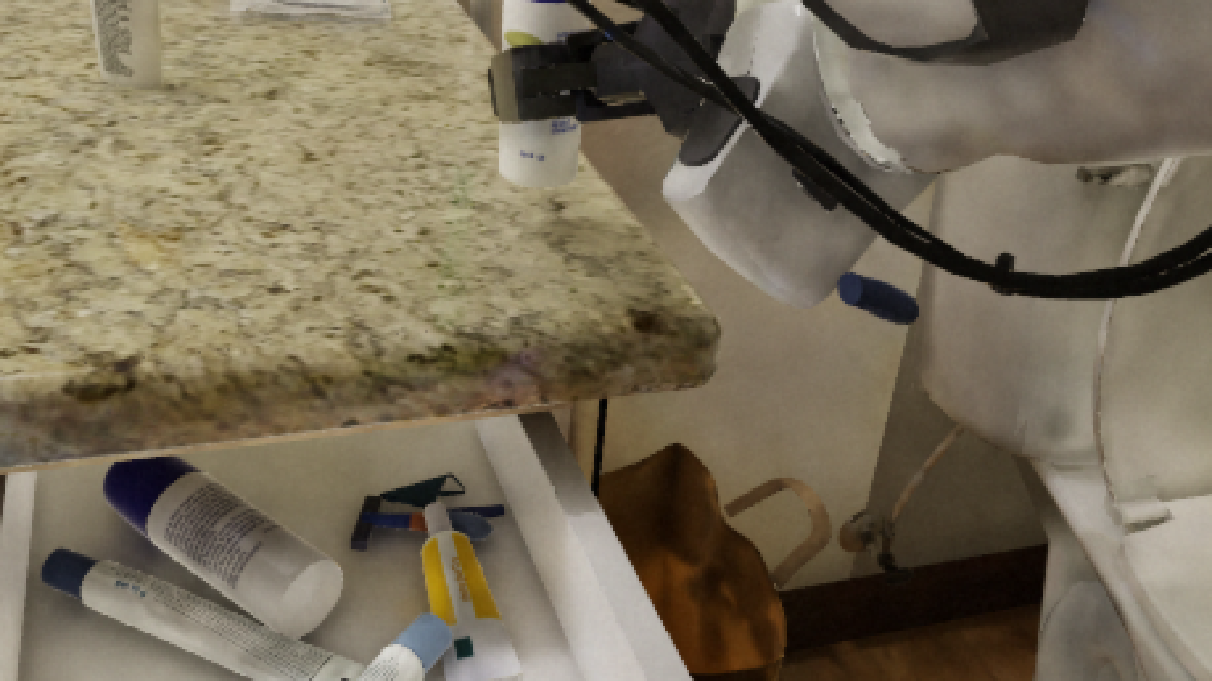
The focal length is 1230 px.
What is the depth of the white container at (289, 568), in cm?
53.7
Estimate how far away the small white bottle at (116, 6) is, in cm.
69.0
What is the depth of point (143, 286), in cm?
49.5
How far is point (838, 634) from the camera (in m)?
1.54
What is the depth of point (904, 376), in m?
1.37
